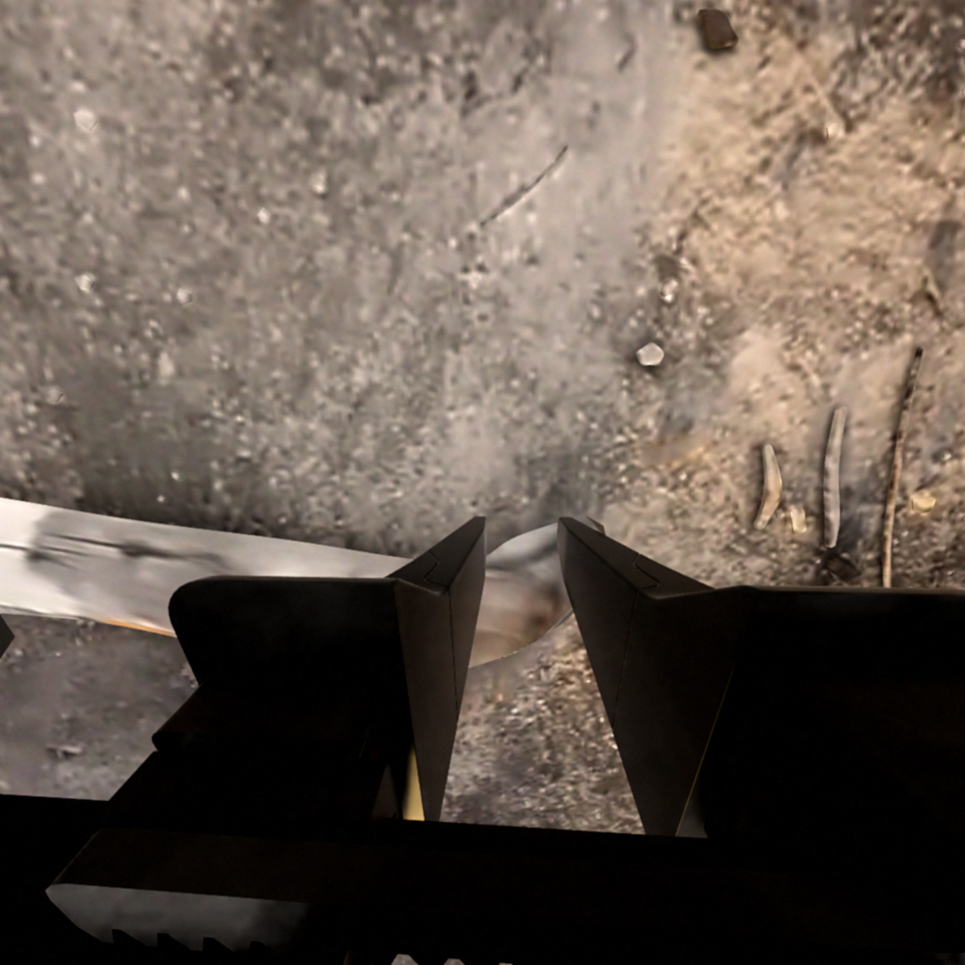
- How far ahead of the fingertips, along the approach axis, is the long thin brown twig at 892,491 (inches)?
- 3.4 in.
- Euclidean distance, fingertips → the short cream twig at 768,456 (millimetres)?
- 165 mm.
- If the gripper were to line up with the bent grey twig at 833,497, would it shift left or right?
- Right.
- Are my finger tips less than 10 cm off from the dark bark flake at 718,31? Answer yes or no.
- No.
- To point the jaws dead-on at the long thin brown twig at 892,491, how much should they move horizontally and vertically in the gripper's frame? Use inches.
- 8.8 in to the right; 0.5 in down.
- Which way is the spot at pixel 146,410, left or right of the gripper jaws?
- Left.
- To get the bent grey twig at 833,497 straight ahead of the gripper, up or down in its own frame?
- Down.
